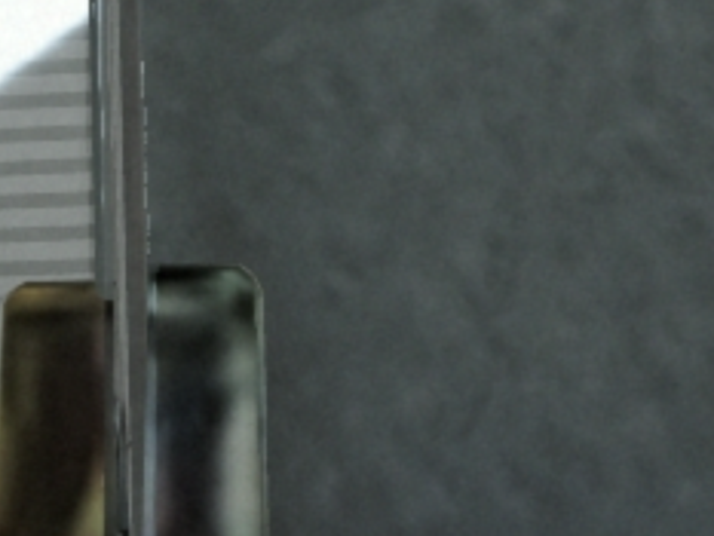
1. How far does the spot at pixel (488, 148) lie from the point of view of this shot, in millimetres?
207 millimetres
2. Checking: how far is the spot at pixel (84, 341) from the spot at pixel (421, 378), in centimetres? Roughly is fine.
8 centimetres
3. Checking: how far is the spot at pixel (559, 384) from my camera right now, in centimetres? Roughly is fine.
21 centimetres
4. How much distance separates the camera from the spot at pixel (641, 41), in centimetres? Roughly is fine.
21 centimetres
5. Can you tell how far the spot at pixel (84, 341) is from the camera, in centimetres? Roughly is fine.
13 centimetres
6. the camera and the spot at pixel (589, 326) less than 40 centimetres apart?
yes
